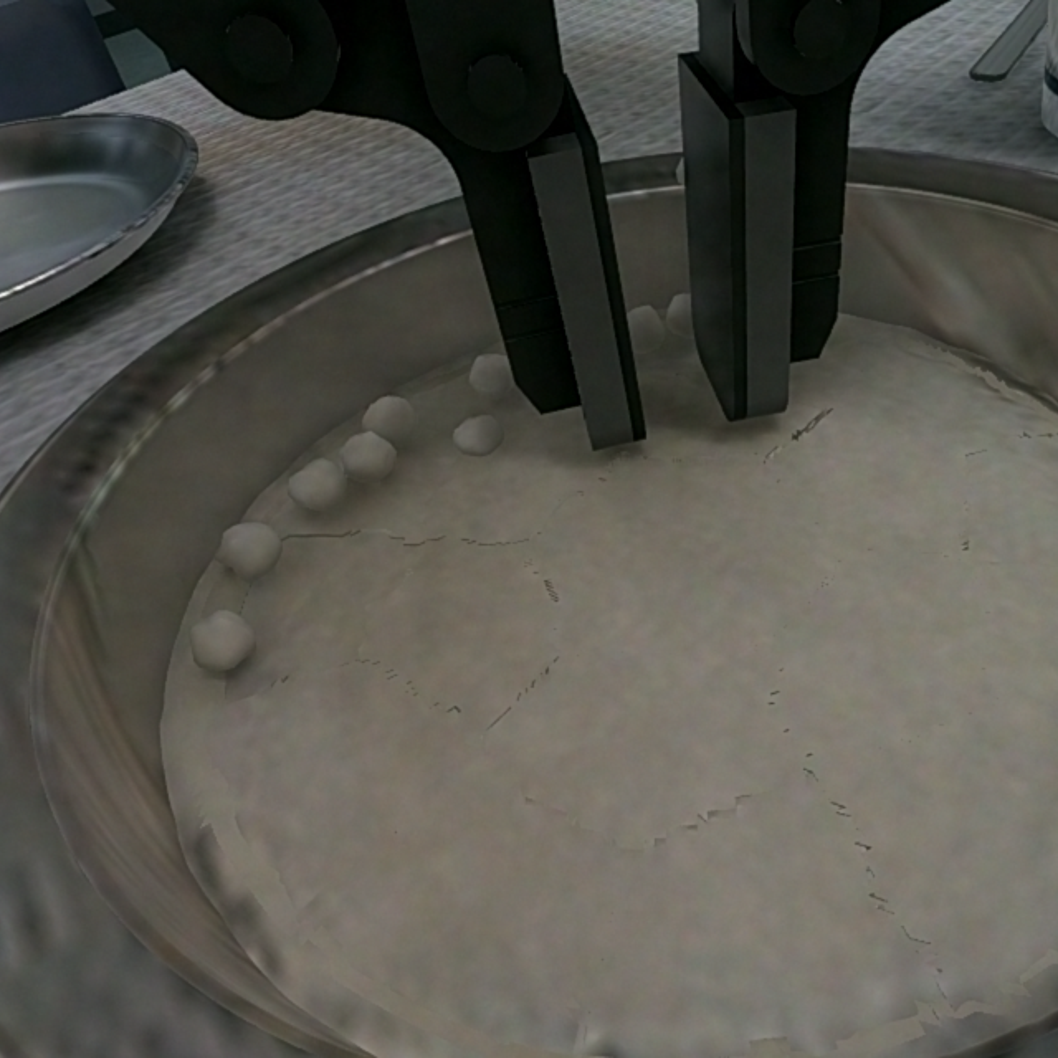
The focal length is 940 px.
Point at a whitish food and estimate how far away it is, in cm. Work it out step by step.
Pixel: (627, 534)
Endpoints: (524, 559), (846, 555)
Apparent span = √((846 − 524)² + (559 − 555)²) = 322 px
Actual span ≈ 3.4 cm
Depth = focal length × actual span / apparent span = 940 × 3.4 / 322 = 9.9 cm
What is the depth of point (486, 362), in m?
0.125
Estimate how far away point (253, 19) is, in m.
0.074
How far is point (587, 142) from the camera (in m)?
0.088
